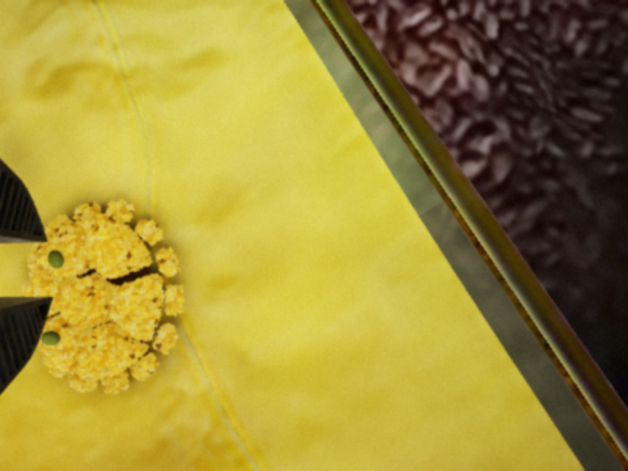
Operator: whats the distance to the surface at (347, 289) from the gripper fingers
Spell it out.
Robot: ninety-seven millimetres
Operator: For the surface at (59, 42), what's the left/right correction for the gripper? Spell it out.
Robot: right two millimetres
Operator: Looking at this photo, what's the depth of the surface at (59, 42)? Spell it out.
Robot: two hundred ten millimetres
